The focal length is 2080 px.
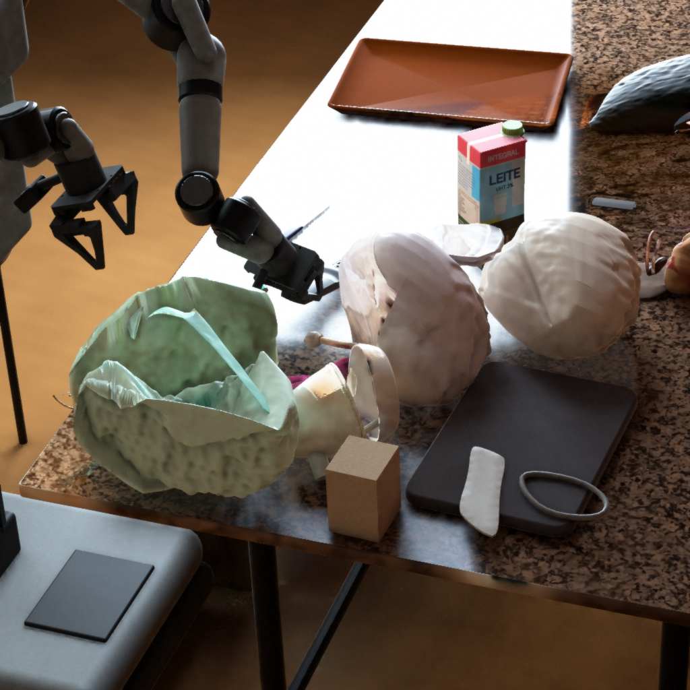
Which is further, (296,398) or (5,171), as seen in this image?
(5,171)

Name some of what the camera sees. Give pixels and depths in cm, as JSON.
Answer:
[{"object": "dark rectangular slab", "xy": [544, 476], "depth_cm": 271.7}, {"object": "white plastic bag", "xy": [422, 337], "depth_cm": 283.0}, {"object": "small brown box", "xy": [352, 473], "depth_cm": 261.3}, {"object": "green plastic bag", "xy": [222, 427], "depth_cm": 260.5}, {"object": "brown tray", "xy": [510, 94], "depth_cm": 365.6}]

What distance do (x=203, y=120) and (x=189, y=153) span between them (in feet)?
0.17

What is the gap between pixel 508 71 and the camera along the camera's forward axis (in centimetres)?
373.3

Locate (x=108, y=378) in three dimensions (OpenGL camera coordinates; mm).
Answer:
(-305, -43, -2684)

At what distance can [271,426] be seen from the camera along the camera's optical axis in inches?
101.79

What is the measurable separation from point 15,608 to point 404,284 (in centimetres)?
101.7

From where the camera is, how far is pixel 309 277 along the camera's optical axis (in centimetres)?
301.5

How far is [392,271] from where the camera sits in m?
2.86

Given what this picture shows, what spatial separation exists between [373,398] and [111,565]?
846 millimetres

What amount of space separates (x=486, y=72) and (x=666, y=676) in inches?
50.70

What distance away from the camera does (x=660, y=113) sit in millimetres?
3512

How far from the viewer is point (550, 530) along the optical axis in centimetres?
264.0

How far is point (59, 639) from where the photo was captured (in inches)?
133.48

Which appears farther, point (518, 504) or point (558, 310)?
point (558, 310)

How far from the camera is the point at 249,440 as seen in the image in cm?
262.1

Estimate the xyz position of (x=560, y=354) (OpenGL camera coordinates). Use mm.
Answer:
(302, -13, -2912)

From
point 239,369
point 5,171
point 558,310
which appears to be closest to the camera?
point 239,369
